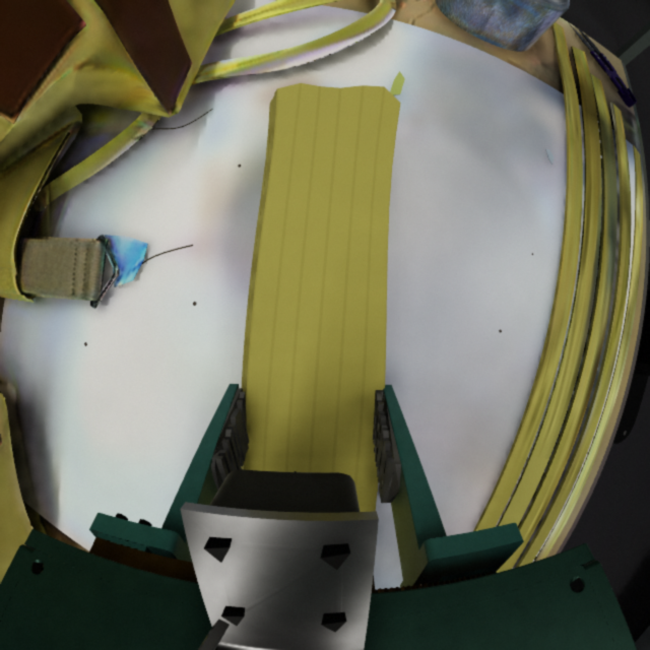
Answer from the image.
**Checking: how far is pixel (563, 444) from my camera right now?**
164 mm from the camera.

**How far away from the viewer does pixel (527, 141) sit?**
Somewhere near 166 mm.

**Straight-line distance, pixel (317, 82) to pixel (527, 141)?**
Roughly 143 mm.

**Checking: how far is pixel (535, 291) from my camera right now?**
168 mm or so.

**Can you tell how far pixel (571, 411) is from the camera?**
I'd say 164 mm.

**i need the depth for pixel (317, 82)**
The depth is 167 mm.

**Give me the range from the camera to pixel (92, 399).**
Looks like 169 mm.

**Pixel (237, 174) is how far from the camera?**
It's 167 mm away.

